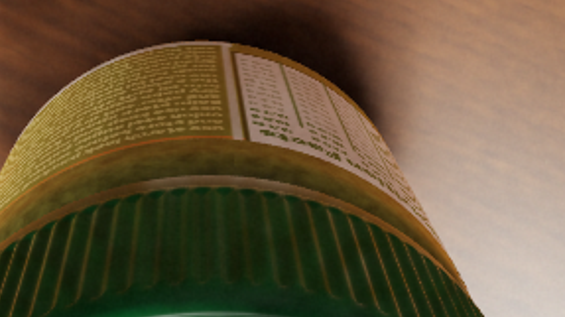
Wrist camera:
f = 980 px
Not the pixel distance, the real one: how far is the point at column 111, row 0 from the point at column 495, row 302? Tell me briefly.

Best guess: 8.3 cm.

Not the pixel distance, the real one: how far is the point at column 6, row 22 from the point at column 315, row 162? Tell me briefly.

Best guess: 6.7 cm.

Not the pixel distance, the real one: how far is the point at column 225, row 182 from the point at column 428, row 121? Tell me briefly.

Best guess: 7.3 cm.

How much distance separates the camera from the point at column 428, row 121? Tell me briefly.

The camera is 15.8 cm from the point at column 428, row 121.

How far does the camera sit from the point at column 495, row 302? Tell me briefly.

Roughly 17.1 cm.

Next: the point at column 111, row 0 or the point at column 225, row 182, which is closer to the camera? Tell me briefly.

The point at column 225, row 182, by the look of it.

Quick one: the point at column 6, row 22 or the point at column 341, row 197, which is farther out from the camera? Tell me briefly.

The point at column 6, row 22 is more distant.

